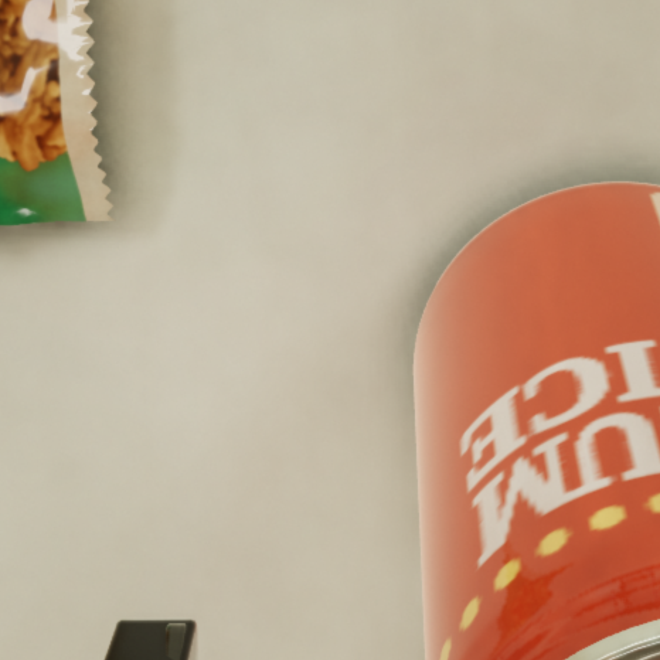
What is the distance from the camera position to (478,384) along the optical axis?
21.1cm

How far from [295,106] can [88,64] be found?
0.106 ft

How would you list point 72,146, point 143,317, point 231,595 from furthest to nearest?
point 231,595 > point 143,317 > point 72,146

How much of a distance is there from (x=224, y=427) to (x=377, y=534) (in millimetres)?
31

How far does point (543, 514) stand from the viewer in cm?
17.7

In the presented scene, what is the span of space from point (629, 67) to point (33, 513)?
115 millimetres

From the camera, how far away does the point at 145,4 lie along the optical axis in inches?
9.37

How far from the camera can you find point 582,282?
215mm

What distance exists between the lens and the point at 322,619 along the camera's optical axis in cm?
28.5

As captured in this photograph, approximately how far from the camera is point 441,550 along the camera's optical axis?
195 mm

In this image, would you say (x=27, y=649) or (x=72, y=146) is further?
(x=27, y=649)

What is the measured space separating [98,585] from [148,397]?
0.04 m

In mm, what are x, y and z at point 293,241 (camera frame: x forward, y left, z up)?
(254, 5, 13)

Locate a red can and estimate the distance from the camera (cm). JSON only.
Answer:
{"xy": [643, 639], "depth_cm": 15.6}

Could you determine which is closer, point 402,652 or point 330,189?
point 330,189

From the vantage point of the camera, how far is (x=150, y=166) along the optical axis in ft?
0.82

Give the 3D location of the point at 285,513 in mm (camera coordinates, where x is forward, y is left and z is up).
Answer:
(275, 7, -29)

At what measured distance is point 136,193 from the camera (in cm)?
25.1
